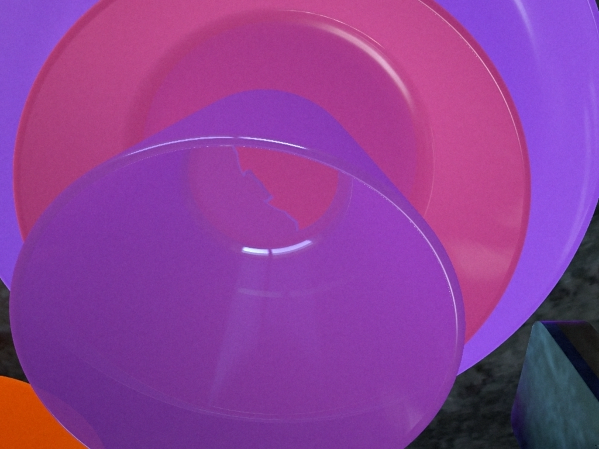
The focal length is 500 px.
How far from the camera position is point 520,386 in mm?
79

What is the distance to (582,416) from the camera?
62mm

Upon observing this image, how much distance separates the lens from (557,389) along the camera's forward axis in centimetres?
6.8

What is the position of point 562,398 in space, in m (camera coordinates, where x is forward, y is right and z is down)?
(0.067, 0.035, 0.023)

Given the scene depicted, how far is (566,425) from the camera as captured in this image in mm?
66

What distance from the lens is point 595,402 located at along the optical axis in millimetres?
59

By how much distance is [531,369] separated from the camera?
0.075m

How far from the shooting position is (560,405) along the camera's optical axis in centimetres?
6.7

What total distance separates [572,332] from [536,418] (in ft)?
0.047

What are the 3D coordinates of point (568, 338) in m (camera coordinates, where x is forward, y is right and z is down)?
(0.068, 0.037, 0.016)

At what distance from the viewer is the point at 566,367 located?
6.5 cm
